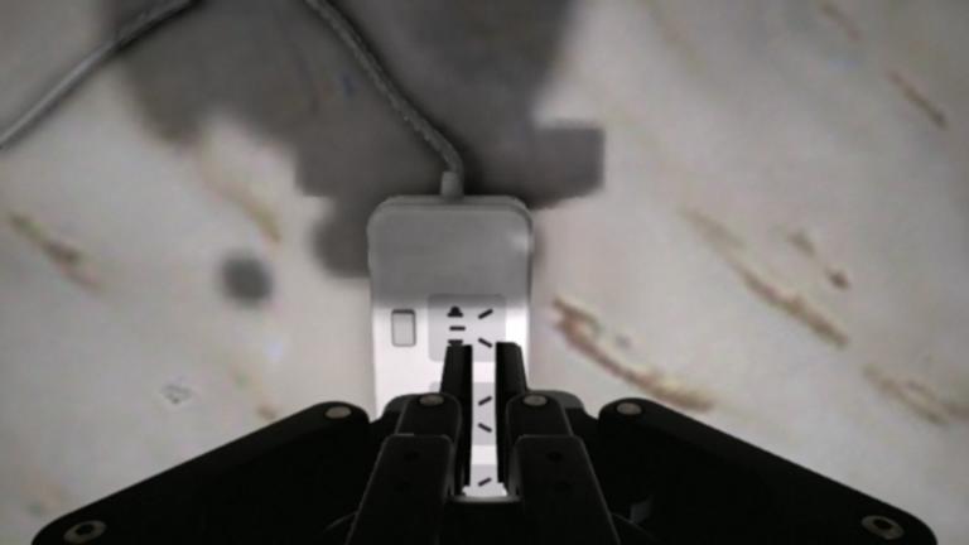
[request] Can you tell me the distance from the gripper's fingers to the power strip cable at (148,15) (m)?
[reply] It's 0.231 meters.
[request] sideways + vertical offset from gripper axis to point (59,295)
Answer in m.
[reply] Go 0.209 meters left and 0.017 meters down.
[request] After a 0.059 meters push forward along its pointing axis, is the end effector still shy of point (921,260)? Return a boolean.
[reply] True
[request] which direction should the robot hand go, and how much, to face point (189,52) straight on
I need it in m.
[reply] Adjust 0.133 meters left and 0.097 meters up.
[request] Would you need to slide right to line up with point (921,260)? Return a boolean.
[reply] True
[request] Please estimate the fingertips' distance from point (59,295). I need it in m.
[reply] Looks like 0.256 meters.
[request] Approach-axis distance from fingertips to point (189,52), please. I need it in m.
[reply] 0.145 meters ahead.
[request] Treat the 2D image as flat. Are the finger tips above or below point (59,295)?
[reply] In the 2D image, the finger tips are below point (59,295).
